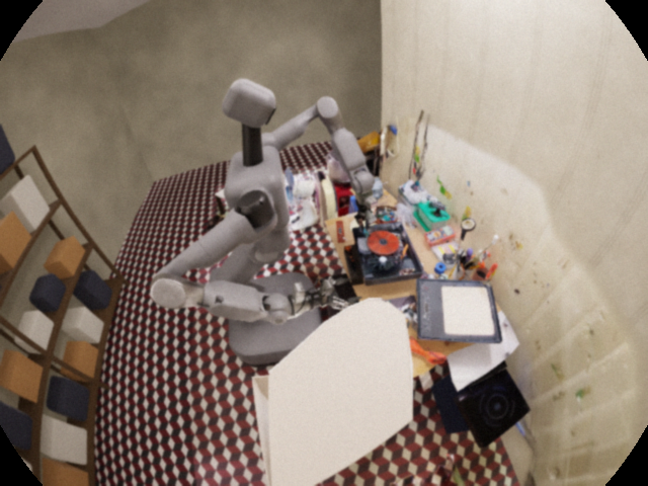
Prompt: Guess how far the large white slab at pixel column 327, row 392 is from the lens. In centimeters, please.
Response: 49.9

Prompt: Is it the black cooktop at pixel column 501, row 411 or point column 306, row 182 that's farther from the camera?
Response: point column 306, row 182

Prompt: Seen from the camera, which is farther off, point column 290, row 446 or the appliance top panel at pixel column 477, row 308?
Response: appliance top panel at pixel column 477, row 308

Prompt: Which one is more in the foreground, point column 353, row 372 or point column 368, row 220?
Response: point column 353, row 372

